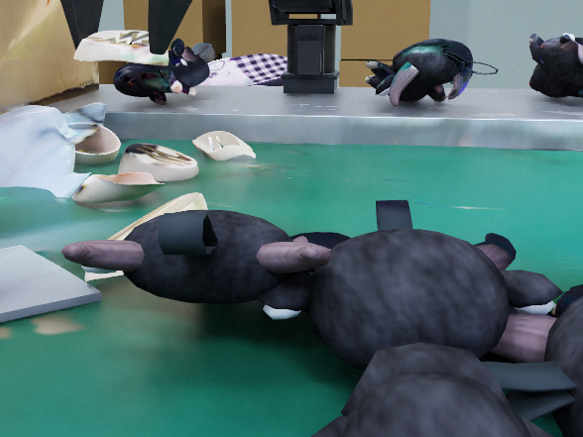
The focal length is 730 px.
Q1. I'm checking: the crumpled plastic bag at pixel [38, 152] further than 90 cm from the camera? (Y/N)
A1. N

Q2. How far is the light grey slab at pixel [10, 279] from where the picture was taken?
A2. approx. 34.0 cm

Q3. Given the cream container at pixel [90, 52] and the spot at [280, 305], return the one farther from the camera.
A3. the cream container at pixel [90, 52]

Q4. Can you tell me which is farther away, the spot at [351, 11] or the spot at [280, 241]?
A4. the spot at [351, 11]

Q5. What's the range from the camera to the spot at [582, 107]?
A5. approx. 74.2 cm

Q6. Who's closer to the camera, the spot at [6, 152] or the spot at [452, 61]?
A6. the spot at [6, 152]

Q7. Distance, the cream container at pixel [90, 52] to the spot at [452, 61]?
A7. approx. 36.5 cm

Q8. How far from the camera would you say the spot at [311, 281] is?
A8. approx. 24.8 cm

